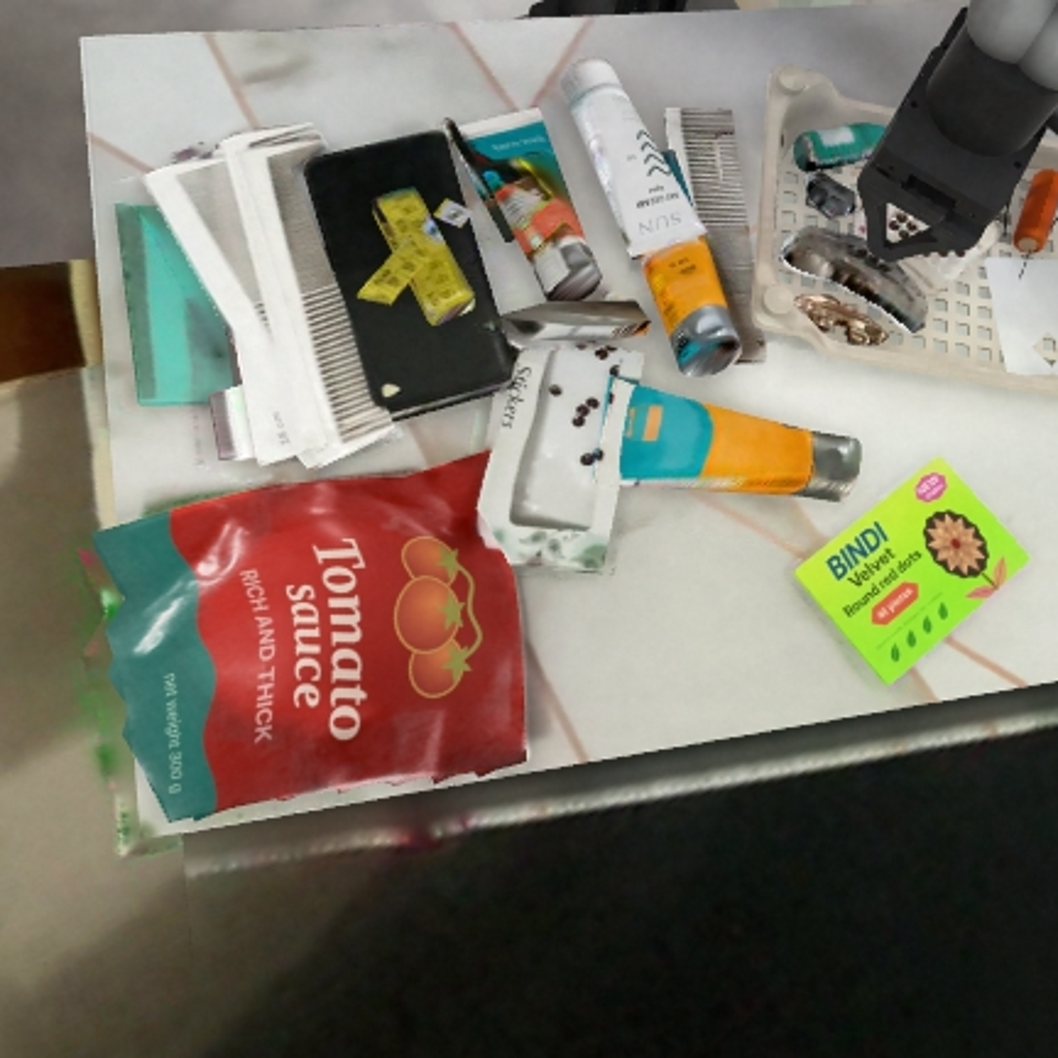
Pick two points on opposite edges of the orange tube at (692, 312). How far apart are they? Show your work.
Actual size ≈ 8.1 cm
Edge pixels: (668, 240), (714, 374)
Size in pixels = sqrt((714 - 668)^2 + (374 - 240)^2) = 142 px
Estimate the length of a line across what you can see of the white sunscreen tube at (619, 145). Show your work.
Actual size ≈ 12.4 cm
Edge pixels: (578, 61), (668, 242)
Size in pixels = sqrt((668 - 578)^2 + (242 - 61)^2) = 202 px
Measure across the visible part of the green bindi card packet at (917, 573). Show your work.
Actual size ≈ 7.9 cm
Edge pixels: (866, 514), (959, 623)
Size in pixels = sqrt((959 - 866)^2 + (623 - 514)^2) = 143 px
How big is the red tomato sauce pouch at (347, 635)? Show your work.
Actual size ≈ 20.2 cm
Edge pixels: (108, 676), (518, 607)
Size in pixels = sqrt((518 - 108)^2 + (676 - 607)^2) = 416 px
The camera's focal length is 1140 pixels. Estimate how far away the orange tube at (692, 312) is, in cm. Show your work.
Distance = focal length * actual size / size in pixels = 1140 * 8.1 / 142 = 65.0 cm
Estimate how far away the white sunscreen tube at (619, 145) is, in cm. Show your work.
Distance = focal length * actual size / size in pixels = 1140 * 12.4 / 202 = 70.0 cm
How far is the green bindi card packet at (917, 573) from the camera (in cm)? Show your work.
Distance = focal length * actual size / size in pixels = 1140 * 7.9 / 143 = 63.0 cm
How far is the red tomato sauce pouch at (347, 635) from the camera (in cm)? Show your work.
Distance = focal length * actual size / size in pixels = 1140 * 20.2 / 416 = 55.4 cm
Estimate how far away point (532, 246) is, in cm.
64.8
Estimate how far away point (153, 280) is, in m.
0.625
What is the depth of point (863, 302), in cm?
69.2
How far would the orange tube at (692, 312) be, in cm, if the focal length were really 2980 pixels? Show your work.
Distance = focal length * actual size / size in pixels = 2980 * 8.1 / 142 = 170.0 cm
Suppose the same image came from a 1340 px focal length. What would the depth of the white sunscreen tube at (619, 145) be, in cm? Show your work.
Distance = focal length * actual size / size in pixels = 1340 * 12.4 / 202 = 82.3 cm
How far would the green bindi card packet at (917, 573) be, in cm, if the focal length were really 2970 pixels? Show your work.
Distance = focal length * actual size / size in pixels = 2970 * 7.9 / 143 = 164.1 cm
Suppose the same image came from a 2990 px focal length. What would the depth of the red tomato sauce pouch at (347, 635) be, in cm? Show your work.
Distance = focal length * actual size / size in pixels = 2990 * 20.2 / 416 = 145.2 cm
